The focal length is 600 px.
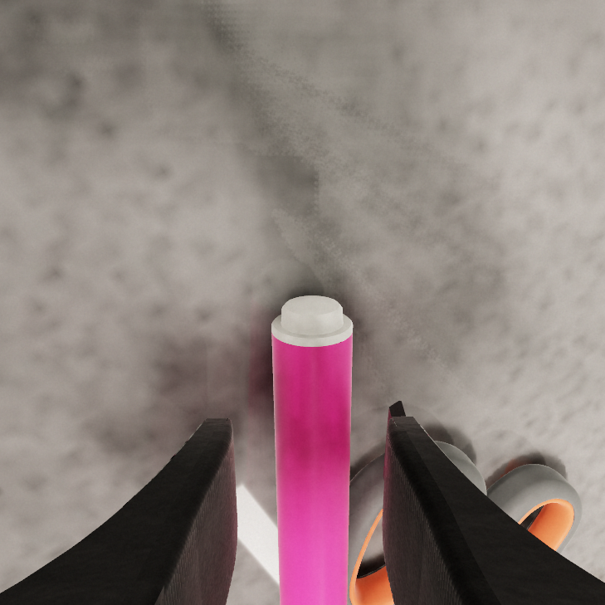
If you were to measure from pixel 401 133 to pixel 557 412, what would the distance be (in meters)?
0.095

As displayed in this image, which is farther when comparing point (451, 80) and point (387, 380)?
point (387, 380)

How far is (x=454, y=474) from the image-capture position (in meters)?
0.088

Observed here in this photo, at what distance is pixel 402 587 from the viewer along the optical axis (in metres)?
0.094

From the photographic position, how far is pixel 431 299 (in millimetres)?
132

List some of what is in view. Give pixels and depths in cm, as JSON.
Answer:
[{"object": "pink pen", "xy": [304, 446], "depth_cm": 11.6}]

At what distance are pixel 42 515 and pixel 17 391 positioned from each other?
0.032 m

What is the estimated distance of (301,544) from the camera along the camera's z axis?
0.408ft

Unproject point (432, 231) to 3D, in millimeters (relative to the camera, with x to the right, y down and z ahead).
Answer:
(27, -15, 124)

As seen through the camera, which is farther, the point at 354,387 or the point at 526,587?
the point at 354,387

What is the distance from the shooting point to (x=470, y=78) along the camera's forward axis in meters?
0.111

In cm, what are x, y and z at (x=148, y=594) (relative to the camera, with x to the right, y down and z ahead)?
(-1.6, 2.9, 6.1)

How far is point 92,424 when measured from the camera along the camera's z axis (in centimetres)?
12.0

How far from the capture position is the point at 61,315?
0.108 metres

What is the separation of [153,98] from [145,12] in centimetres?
1.2

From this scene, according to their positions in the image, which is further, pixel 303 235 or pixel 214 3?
pixel 303 235

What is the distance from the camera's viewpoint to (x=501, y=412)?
0.156 metres
